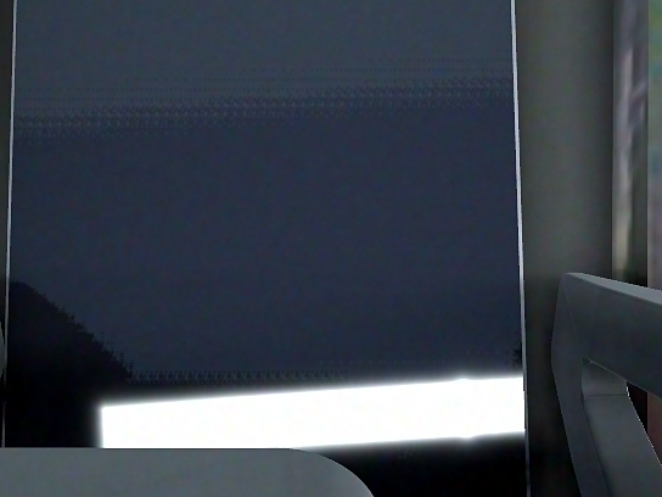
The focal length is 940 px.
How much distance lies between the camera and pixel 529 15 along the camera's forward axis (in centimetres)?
14.5

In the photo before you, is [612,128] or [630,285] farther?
[612,128]

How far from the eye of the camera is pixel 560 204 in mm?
142

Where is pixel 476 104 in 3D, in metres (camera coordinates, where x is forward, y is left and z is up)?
(0.136, -0.021, 0.021)

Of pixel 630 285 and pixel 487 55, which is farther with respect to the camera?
pixel 487 55

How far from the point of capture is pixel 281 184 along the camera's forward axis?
0.135m

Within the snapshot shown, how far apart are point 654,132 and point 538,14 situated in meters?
0.030

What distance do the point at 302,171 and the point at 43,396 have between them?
49 mm

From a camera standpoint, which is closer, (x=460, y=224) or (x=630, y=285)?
(x=630, y=285)

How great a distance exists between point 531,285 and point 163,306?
0.054m

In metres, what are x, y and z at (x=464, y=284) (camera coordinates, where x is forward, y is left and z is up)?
(0.133, -0.019, -0.005)

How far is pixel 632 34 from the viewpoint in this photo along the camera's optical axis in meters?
0.135

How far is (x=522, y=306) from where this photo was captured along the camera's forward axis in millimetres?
133

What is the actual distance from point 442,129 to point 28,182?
61 millimetres

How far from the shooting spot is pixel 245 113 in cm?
13.6

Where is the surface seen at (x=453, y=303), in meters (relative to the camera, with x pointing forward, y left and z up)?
(0.133, -0.017, -0.008)

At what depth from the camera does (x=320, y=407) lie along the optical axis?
0.431 feet

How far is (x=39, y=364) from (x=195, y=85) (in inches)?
1.81

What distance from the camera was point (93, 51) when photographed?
0.138 m

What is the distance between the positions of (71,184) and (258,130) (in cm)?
2.8

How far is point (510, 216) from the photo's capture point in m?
0.134
